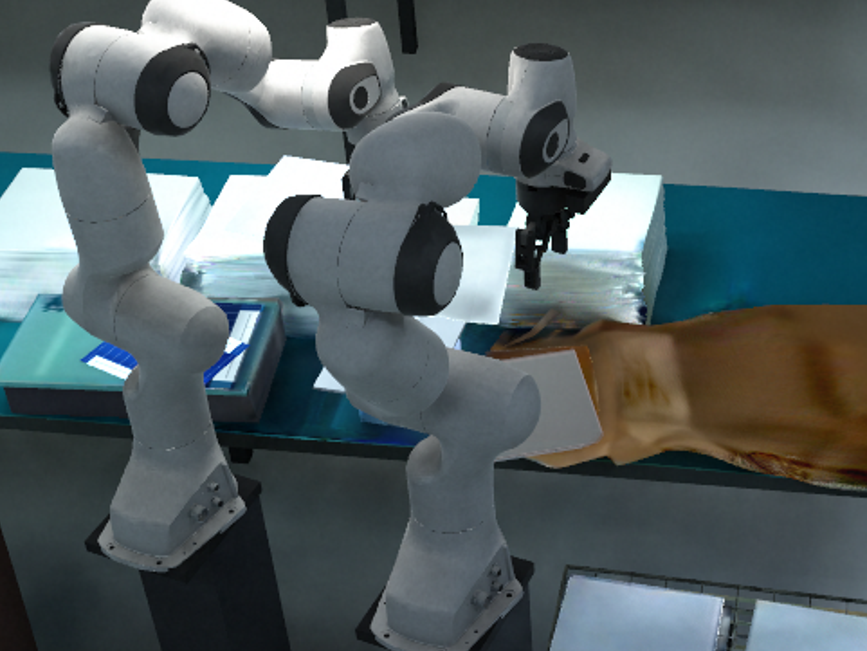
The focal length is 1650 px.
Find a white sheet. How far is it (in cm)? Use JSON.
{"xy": [606, 626], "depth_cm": 241.6}
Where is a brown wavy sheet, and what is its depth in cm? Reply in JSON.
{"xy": [790, 395], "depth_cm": 252.8}
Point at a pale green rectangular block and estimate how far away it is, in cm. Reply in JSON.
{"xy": [49, 338], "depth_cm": 260.6}
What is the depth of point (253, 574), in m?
2.512
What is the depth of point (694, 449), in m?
2.397
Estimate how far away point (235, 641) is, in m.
2.512
